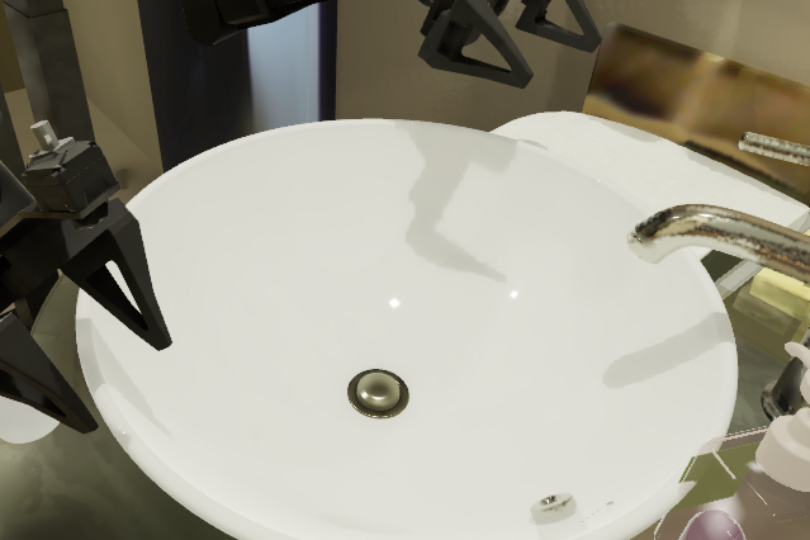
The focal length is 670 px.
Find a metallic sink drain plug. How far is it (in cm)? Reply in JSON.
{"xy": [369, 388], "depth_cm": 56.1}
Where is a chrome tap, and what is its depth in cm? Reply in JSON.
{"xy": [652, 233], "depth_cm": 41.1}
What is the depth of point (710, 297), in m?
0.456
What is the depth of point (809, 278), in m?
0.379
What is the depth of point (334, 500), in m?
0.444
